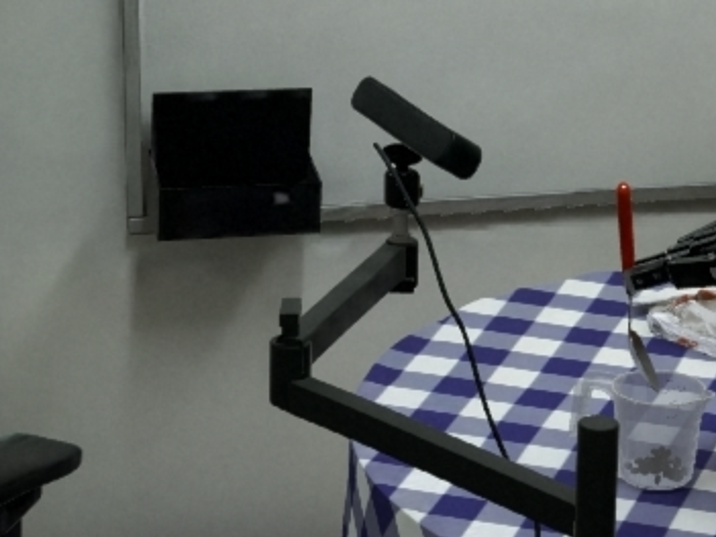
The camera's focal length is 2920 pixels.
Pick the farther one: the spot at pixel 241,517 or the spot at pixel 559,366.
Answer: the spot at pixel 241,517
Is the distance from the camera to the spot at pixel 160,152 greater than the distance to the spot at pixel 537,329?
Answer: yes
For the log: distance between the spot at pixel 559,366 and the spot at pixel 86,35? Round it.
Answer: 3 feet
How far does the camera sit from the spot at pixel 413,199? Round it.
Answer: 7 feet
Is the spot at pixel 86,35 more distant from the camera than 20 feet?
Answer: no
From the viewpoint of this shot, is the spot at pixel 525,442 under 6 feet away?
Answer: no
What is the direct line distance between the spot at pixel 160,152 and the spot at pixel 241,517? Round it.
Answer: 2 feet
